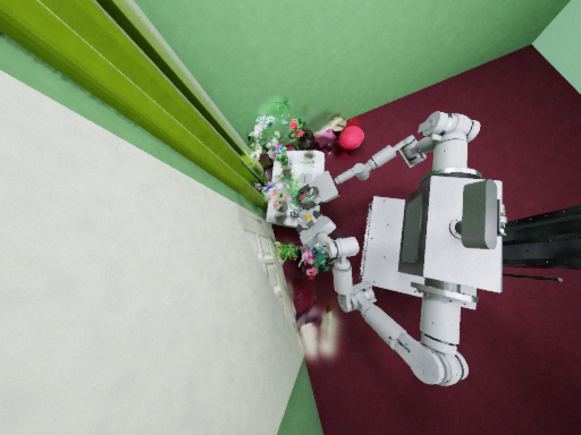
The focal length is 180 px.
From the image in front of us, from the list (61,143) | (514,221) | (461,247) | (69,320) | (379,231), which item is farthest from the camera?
(379,231)

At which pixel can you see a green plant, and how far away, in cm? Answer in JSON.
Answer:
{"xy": [288, 247], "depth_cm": 135.5}

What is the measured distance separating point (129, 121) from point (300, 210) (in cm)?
99.8

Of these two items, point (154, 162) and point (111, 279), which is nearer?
point (111, 279)

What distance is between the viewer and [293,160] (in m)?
1.460

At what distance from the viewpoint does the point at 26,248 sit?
0.289 metres

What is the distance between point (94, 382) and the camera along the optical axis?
312 millimetres

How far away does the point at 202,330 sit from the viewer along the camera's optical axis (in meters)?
0.559

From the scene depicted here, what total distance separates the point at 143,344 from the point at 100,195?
0.343m

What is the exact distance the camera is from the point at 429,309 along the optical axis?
56.8 cm

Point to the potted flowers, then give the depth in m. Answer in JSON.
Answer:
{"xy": [283, 209], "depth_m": 1.321}

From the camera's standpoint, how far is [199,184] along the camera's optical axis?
792mm

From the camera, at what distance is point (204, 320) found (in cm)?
58.0

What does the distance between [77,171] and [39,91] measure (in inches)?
6.87

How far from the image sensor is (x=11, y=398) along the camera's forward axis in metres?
0.238

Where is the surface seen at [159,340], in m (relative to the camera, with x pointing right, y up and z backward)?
(-0.307, -0.288, -0.432)

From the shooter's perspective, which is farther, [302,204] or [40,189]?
[302,204]

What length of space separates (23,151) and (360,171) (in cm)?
114.7

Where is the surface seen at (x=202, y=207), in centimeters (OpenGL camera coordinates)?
(-36.2, 4.0, -76.0)
